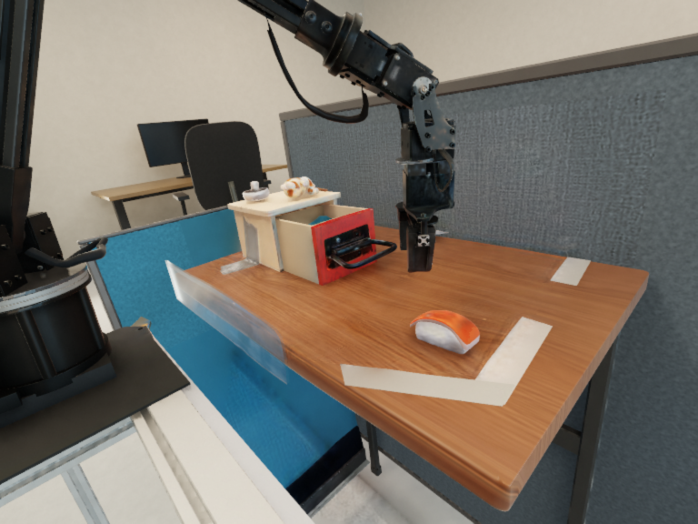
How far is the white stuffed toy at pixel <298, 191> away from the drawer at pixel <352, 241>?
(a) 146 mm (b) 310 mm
a
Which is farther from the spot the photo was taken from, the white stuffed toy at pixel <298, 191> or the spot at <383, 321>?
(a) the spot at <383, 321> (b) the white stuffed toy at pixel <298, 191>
b
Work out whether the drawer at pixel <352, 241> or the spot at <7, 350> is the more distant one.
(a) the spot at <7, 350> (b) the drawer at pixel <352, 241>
b
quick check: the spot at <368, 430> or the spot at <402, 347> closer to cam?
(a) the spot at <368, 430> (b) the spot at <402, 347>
b
